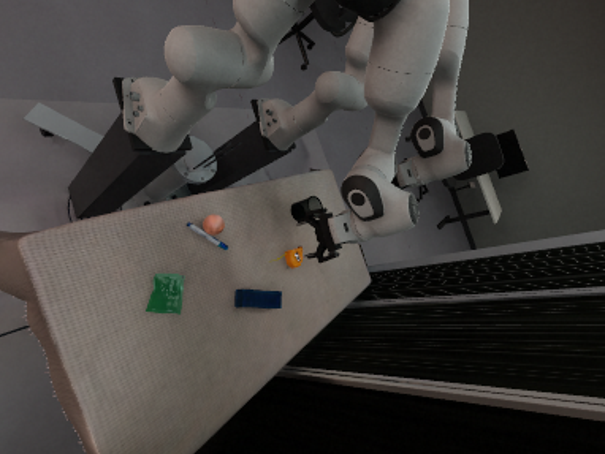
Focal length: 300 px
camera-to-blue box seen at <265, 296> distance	94.4 centimetres
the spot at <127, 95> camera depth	77.8 centimetres
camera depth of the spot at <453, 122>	89.7 centimetres
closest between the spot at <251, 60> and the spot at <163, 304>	the spot at <251, 60>
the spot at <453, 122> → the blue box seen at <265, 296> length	77.1 centimetres
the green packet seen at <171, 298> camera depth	76.6 centimetres
